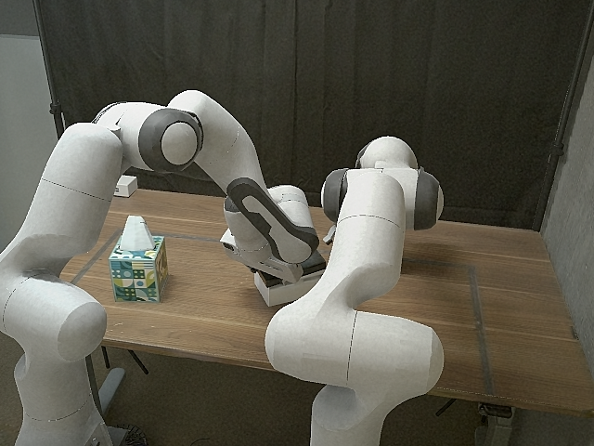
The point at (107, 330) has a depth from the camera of 1.4 m.
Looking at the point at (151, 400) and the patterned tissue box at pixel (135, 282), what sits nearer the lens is the patterned tissue box at pixel (135, 282).
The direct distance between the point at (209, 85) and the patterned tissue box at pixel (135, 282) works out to 0.7 m.
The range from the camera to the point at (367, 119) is 1.8 m.
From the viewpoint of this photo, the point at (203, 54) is 1.8 m away.
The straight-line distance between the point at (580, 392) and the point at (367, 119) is 0.9 m.
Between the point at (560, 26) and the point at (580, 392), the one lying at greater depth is the point at (560, 26).
